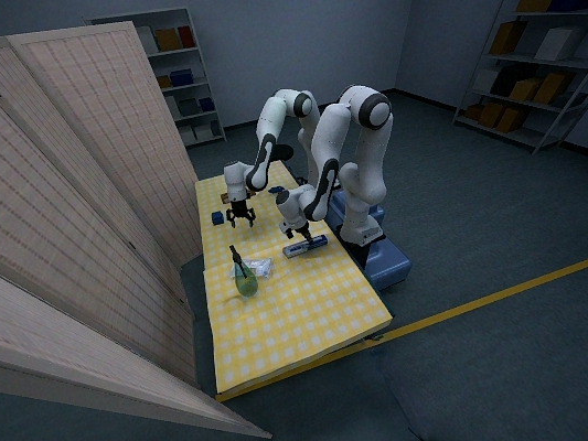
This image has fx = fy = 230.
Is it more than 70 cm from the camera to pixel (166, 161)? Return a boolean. True
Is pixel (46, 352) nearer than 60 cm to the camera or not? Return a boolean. True
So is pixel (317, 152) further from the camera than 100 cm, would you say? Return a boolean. False
